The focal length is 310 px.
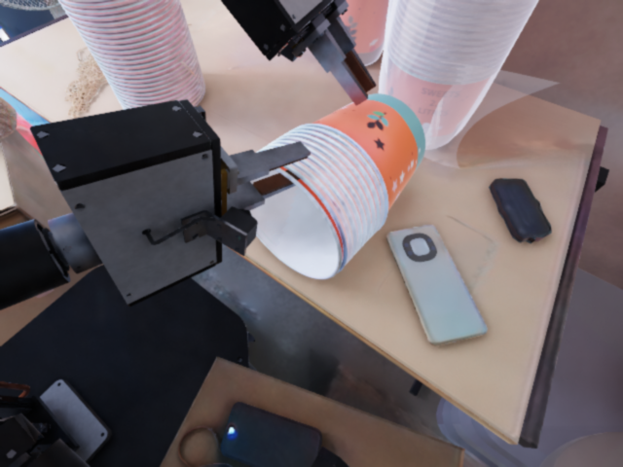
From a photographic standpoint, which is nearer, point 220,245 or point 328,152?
point 220,245

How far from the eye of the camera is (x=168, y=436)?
613mm

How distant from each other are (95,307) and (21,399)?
0.704 feet

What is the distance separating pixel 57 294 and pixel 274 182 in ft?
3.48

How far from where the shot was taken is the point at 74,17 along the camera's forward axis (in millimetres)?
456

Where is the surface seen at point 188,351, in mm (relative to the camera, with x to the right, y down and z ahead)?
(-272, 262, 695)

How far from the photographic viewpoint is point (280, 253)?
431 mm

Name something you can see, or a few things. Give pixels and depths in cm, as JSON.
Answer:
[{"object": "phone", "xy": [455, 303], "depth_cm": 39.4}, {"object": "black power bank", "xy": [264, 439], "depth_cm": 46.8}]

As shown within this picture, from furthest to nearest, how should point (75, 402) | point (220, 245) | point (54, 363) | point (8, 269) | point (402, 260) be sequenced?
1. point (54, 363)
2. point (75, 402)
3. point (402, 260)
4. point (220, 245)
5. point (8, 269)

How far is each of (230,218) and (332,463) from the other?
0.668ft

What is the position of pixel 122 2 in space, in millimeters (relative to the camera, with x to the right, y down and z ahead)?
(-261, -318, 432)

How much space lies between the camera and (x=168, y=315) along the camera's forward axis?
73.7 cm

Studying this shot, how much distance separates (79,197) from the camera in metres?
0.15

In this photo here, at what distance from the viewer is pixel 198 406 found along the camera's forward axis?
20.31 inches

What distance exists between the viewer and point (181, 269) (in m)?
0.26

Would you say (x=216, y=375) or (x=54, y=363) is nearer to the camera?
(x=216, y=375)

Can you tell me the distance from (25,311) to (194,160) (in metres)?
1.15

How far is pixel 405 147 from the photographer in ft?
1.26
